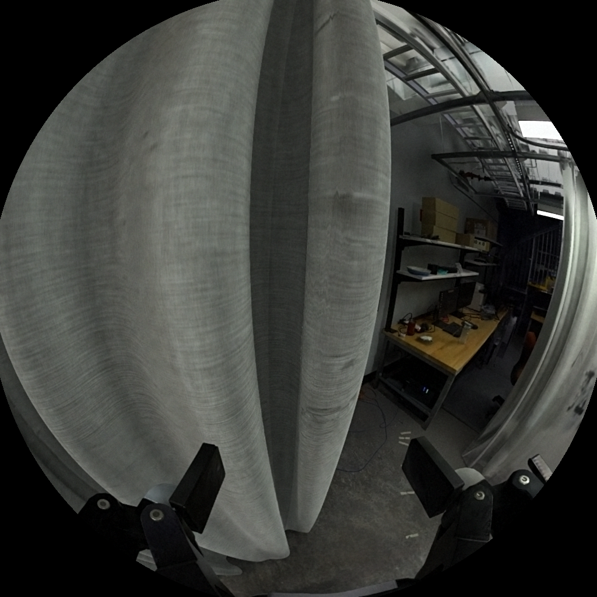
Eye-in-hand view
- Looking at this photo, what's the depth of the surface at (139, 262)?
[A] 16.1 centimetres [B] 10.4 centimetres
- [B] 10.4 centimetres
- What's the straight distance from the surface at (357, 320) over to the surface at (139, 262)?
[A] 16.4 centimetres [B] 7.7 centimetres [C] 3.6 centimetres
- [A] 16.4 centimetres
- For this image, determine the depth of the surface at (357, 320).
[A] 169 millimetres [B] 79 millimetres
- [A] 169 millimetres
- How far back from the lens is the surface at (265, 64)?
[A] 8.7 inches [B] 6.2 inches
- [B] 6.2 inches
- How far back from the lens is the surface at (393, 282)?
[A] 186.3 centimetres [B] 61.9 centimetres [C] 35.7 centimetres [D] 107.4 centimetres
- [A] 186.3 centimetres
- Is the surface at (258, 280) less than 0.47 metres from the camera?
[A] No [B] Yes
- [B] Yes
